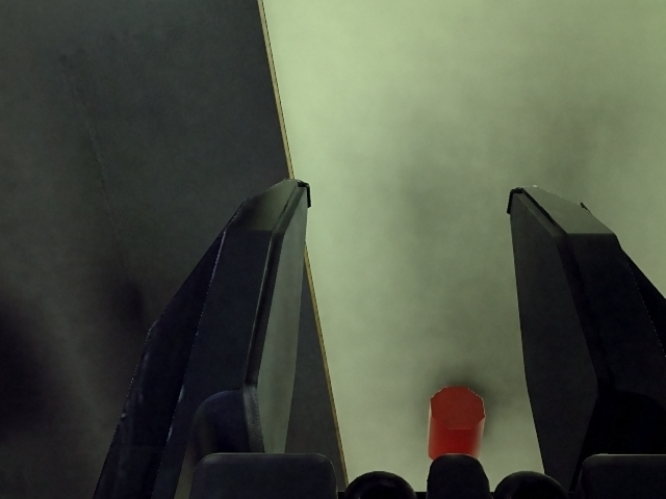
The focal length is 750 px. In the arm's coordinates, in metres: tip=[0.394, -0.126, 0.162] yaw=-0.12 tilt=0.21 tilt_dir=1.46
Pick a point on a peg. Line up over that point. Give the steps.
Peg: at (461, 403)
Spot straight below the gripper: (388, 98)
Gap right in the image ≈ 0.021 m
Gap up in the image ≈ -0.085 m
Image right, in the arm's axes = (cos(yaw), sin(yaw)) = (cos(-0.12), sin(-0.12)) = (0.993, -0.120)
Image up, in the arm's axes = (-sin(yaw), cos(yaw)) = (0.120, 0.993)
Move = gap right × image right + gap up × image up = 0.021 × (0.993, -0.120) + (-0.085) × (0.120, 0.993) = (0.011, -0.087) m
New position = tip + move = (0.394, -0.126) + (0.011, -0.087) = (0.405, -0.213) m
Distance to move = √(0.011² + (-0.087)²) = 0.088 m
Lined up already (within 0.02 m)? 0.088 ≥ 0.02, so no
